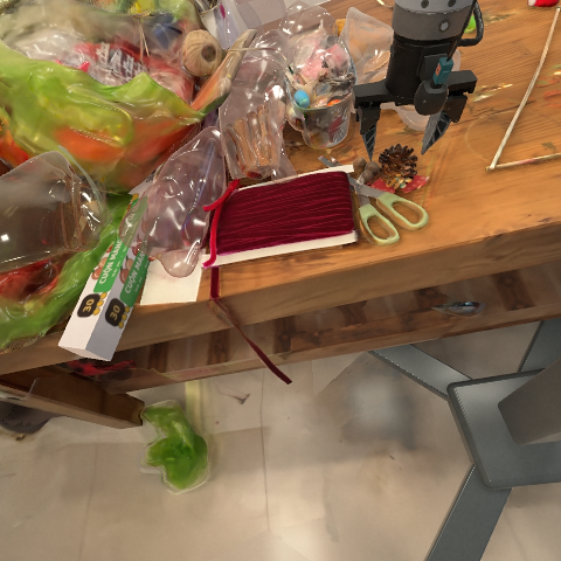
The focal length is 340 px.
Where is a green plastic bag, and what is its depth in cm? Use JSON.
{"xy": [173, 452], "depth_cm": 111.6}
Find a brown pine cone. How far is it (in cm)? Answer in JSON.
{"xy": [403, 165], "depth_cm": 48.8}
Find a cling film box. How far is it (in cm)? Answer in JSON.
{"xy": [111, 279], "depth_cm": 49.5}
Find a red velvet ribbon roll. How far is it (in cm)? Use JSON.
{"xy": [320, 206], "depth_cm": 49.7}
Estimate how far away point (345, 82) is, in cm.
54.3
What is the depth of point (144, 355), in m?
1.117
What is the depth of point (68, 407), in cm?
99.9
